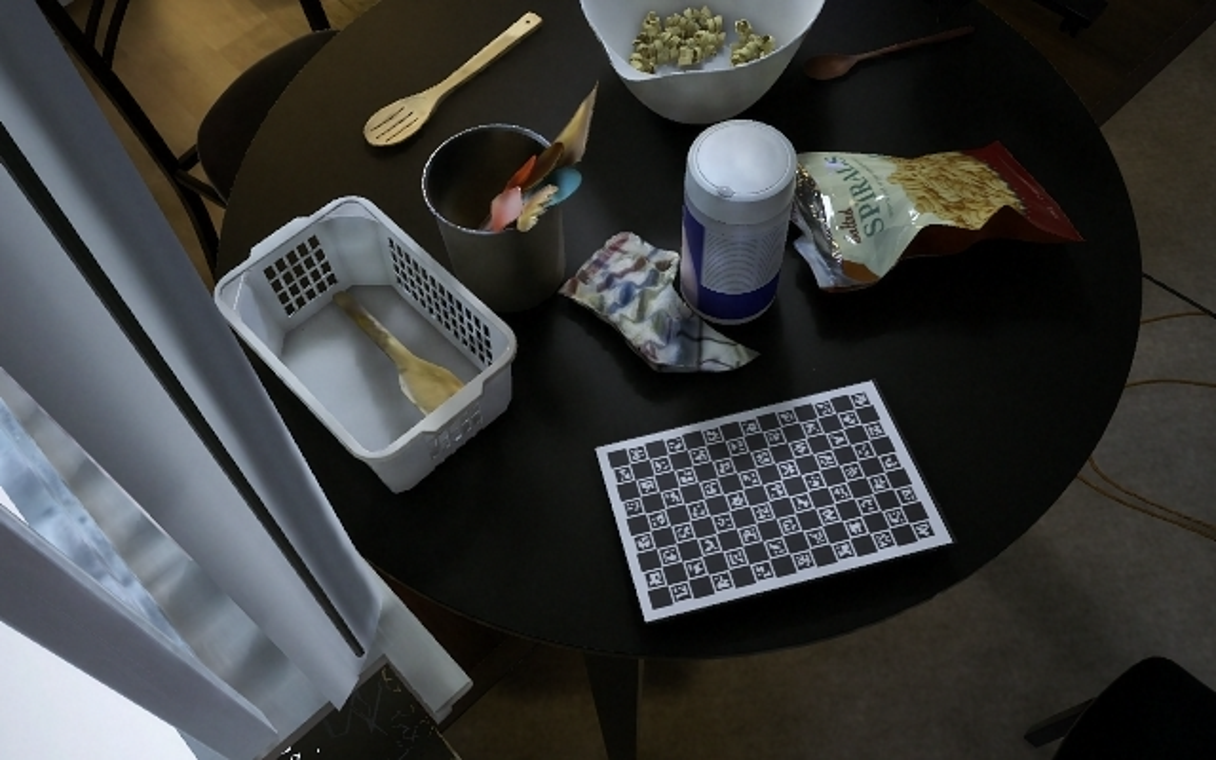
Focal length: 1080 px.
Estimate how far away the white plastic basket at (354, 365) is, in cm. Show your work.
True size ≈ 29.5 cm
Edge pixels: (273, 233), (474, 435)
Apparent size = √((474 − 273)² + (435 − 233)²) = 285 px
Distance from the camera = focal length × true size / apparent size = 1080 × 29.5 / 285 = 111.8 cm
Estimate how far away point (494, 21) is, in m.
1.444
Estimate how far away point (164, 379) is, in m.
0.453
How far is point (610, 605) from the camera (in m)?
1.036
